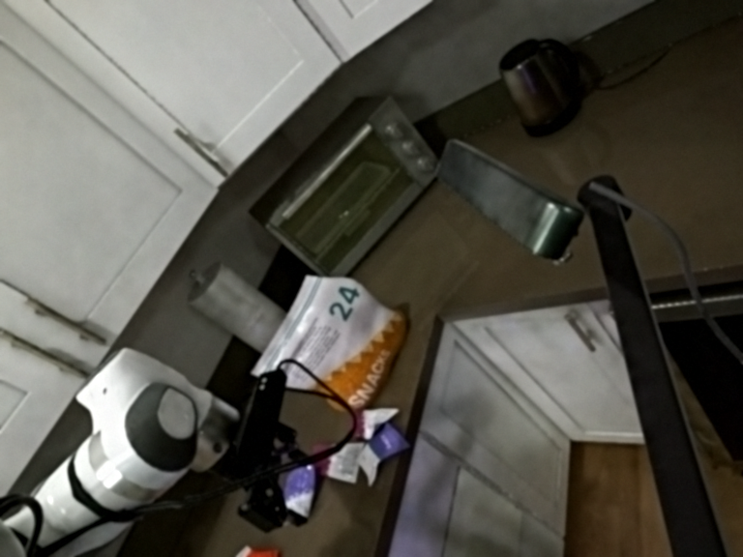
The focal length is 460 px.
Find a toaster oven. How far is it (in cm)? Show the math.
Location: (345, 190)
Opposite edges: (289, 250), (411, 123)
Size in pixels = √((411 - 289)² + (250 - 123)²) = 176 px
Real size ≈ 47.7 cm
Distance = focal length × real size / size in pixels = 460 × 47.7 / 176 = 124.7 cm
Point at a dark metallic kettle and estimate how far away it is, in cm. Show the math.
Location: (531, 65)
Opposite edges: (524, 40), (564, 126)
Size in pixels = √((564 - 524)² + (126 - 40)²) = 95 px
Real size ≈ 22.2 cm
Distance = focal length × real size / size in pixels = 460 × 22.2 / 95 = 107.5 cm
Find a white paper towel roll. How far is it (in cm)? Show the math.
Location: (247, 308)
Opposite edges: (219, 324), (247, 283)
Size in pixels = √((247 - 219)² + (324 - 283)²) = 50 px
Real size ≈ 12.5 cm
Distance = focal length × real size / size in pixels = 460 × 12.5 / 50 = 115.0 cm
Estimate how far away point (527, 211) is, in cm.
29.4
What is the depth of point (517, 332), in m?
1.040
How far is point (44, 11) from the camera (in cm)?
81.5
